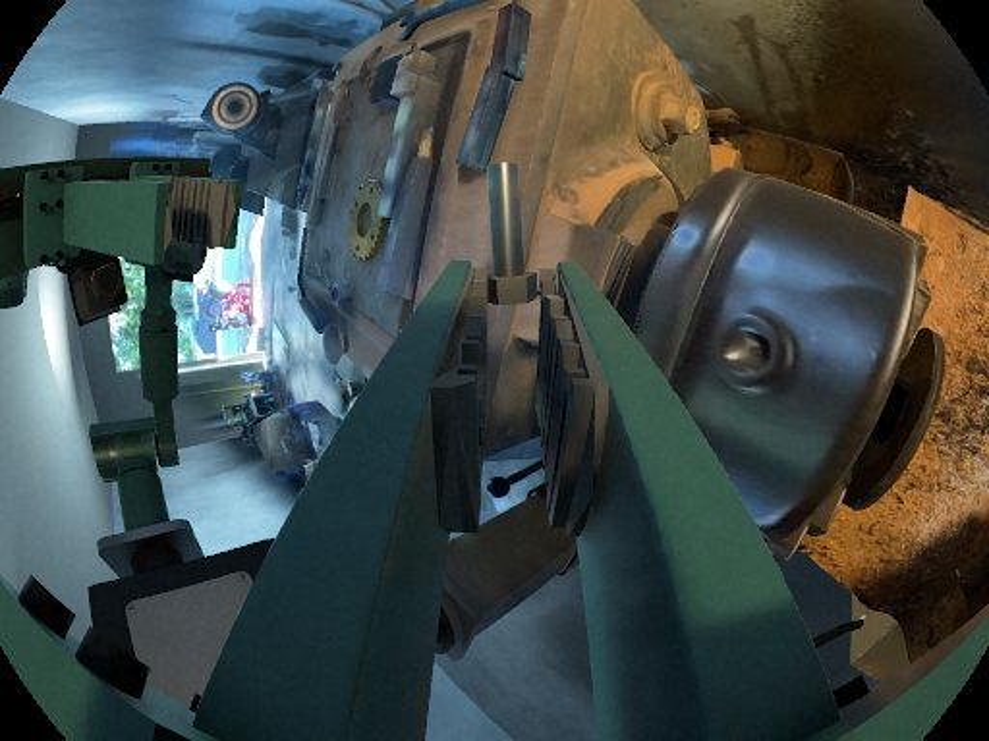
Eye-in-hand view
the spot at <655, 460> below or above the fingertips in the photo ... below
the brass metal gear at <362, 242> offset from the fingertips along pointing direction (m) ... 0.27
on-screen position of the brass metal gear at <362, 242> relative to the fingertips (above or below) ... above
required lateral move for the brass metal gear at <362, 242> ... left
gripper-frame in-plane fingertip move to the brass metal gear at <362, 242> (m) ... left: 0.13, down: 0.04
